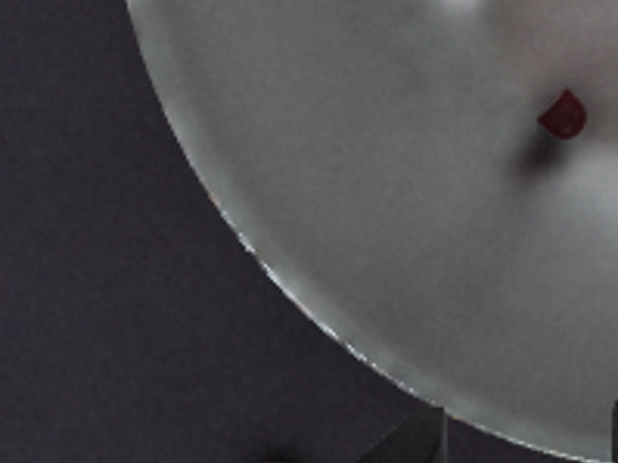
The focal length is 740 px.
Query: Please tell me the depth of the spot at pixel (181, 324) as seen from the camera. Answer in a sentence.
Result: The distance between the lens and the spot at pixel (181, 324) is 240 millimeters.
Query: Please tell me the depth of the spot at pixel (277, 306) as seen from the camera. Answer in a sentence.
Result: The distance between the lens and the spot at pixel (277, 306) is 234 millimeters.
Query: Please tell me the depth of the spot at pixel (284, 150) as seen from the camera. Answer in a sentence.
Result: The distance between the lens and the spot at pixel (284, 150) is 176 millimeters.
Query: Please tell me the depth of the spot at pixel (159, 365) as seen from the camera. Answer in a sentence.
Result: The distance between the lens and the spot at pixel (159, 365) is 241 millimeters.
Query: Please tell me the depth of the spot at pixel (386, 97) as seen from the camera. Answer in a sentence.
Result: The distance between the lens and the spot at pixel (386, 97) is 207 millimeters.
